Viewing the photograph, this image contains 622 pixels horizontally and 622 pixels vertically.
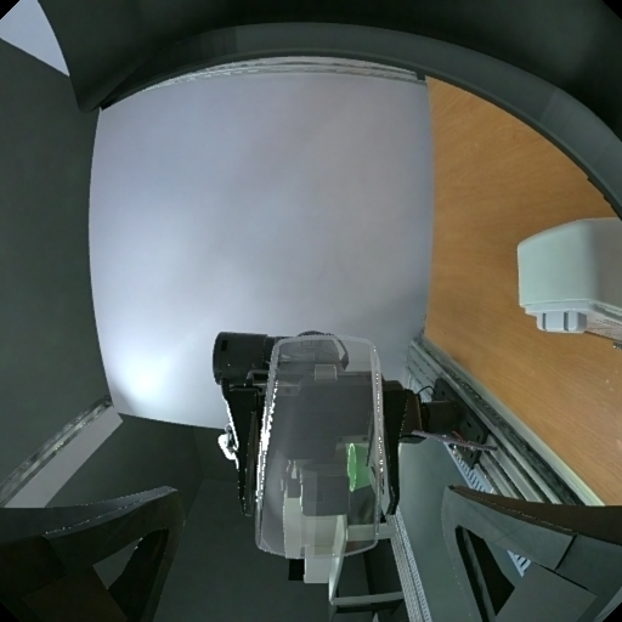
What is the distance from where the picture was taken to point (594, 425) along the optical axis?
17.0cm

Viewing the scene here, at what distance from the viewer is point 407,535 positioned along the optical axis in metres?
0.597

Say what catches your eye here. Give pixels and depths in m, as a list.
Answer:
- clear plastic metronome cover (326, 405): 0.096 m

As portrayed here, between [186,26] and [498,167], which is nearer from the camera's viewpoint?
[186,26]

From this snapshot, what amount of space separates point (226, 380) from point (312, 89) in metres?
0.727

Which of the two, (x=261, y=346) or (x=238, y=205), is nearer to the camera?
(x=261, y=346)

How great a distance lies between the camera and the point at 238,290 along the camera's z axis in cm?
73.0

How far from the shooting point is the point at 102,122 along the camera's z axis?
60.4 centimetres

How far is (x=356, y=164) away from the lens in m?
0.657

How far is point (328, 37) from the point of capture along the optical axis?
0.041ft

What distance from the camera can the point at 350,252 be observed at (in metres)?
0.709

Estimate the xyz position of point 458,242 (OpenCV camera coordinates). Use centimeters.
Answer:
(27.5, -12.8, 48.9)

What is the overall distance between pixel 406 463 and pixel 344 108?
3.138 ft

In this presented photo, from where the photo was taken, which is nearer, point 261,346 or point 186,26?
point 186,26

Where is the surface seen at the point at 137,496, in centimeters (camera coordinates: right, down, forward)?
(-4.9, 5.2, 6.1)

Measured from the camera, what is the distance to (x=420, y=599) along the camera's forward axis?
0.410m

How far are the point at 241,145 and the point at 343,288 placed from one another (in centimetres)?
45.1

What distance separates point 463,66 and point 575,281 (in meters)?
0.083
